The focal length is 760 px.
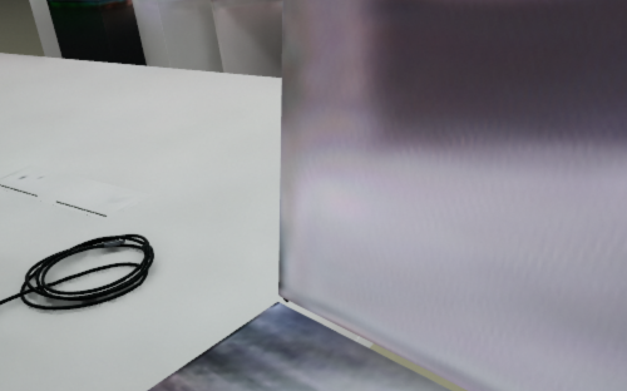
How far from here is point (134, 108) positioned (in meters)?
1.461

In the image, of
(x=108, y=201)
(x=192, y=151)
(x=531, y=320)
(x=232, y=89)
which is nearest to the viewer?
(x=531, y=320)

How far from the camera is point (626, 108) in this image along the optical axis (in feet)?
1.023

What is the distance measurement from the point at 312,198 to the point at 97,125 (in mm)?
1020

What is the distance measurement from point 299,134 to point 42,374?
1.371ft

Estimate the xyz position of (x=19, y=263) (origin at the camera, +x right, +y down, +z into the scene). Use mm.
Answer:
(-365, 85, 936)

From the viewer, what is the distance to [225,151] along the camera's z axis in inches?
46.94

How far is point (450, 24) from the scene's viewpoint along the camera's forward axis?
36.6cm

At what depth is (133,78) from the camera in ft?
5.463

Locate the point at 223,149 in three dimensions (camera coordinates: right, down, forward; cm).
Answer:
(-14.1, -7.2, 119.8)

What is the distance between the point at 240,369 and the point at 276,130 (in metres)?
0.816

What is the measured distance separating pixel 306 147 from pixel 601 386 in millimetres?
208

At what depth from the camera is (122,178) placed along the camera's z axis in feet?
3.755

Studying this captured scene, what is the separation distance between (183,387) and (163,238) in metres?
0.514

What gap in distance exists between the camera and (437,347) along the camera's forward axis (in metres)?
0.412

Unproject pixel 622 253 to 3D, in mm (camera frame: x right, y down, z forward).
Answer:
(129, 24, 325)

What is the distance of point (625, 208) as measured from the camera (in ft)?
1.051

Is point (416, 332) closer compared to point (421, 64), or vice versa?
point (421, 64)

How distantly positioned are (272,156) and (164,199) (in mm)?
185

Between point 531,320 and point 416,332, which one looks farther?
point 416,332

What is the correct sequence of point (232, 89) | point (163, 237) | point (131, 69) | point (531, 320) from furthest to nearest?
point (131, 69) → point (232, 89) → point (163, 237) → point (531, 320)

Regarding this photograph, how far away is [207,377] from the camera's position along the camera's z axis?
1.484ft

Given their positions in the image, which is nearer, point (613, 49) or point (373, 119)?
point (613, 49)
